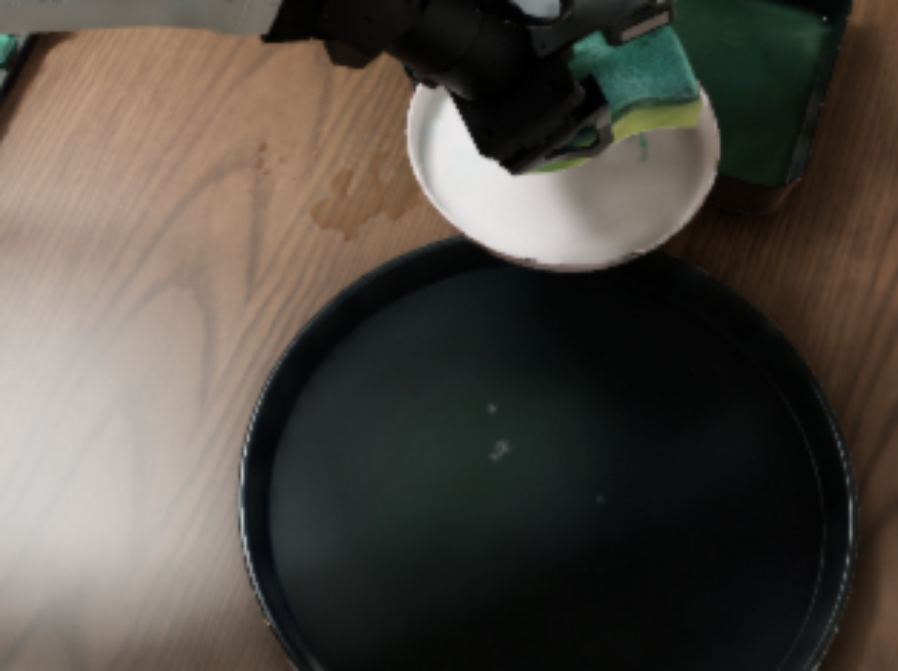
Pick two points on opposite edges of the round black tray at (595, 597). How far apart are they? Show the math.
Physical span ≈ 36.1 cm
Opposite edges: (238, 498), (857, 543)
Apparent span = √((857 − 238)² + (543 − 498)²) = 621 px
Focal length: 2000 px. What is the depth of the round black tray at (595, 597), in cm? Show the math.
Distance from the camera = focal length × physical span / apparent span = 2000 × 36.1 / 621 = 116.3 cm
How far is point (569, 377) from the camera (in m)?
1.232
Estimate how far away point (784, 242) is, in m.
1.293
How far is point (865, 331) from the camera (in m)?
1.259
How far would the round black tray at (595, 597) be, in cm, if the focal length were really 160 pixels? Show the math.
Distance from the camera = focal length × physical span / apparent span = 160 × 36.1 / 621 = 9.3 cm
